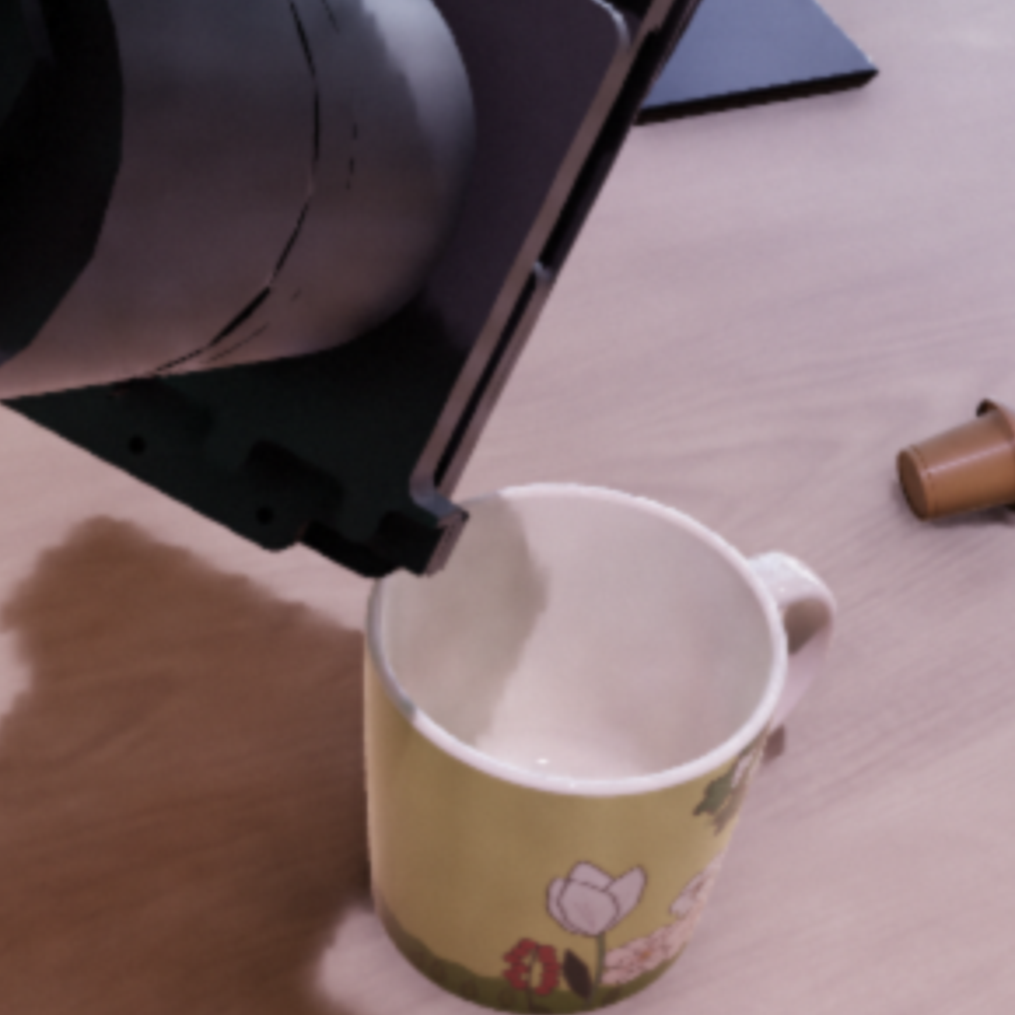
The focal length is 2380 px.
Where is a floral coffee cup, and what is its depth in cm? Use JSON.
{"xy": [635, 642], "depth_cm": 50.7}
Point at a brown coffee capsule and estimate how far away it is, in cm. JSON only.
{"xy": [946, 463], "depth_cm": 60.7}
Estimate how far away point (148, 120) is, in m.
0.208
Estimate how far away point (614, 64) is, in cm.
30.1
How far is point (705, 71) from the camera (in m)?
0.740
